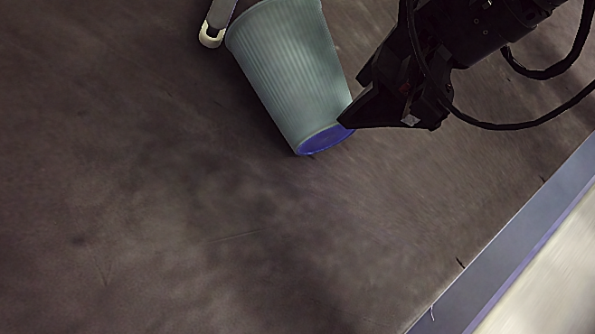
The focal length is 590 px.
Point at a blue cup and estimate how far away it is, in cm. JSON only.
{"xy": [286, 40], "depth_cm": 43.8}
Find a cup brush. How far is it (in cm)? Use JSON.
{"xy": [216, 31], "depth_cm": 48.5}
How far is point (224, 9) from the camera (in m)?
0.497
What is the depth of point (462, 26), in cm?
36.1
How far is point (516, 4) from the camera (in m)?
0.345
